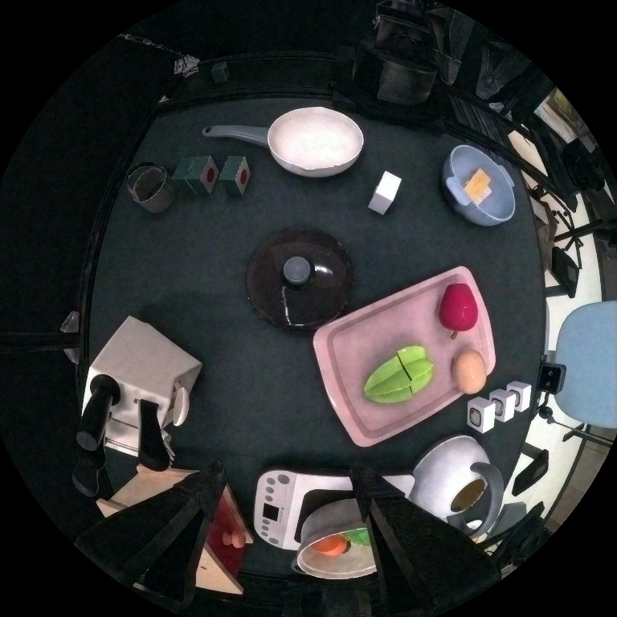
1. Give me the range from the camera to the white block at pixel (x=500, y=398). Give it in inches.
Approximately 8.4 inches.
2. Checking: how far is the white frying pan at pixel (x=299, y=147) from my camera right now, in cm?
Depth: 25.0 centimetres.
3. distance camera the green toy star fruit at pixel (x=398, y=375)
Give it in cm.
I'd say 20.0 centimetres.
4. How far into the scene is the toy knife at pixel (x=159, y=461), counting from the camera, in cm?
Estimated at 8.2 centimetres.
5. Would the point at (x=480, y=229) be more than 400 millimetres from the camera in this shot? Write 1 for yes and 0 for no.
0
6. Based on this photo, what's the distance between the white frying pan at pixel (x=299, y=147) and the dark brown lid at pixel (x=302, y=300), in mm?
Close to 206 millimetres.
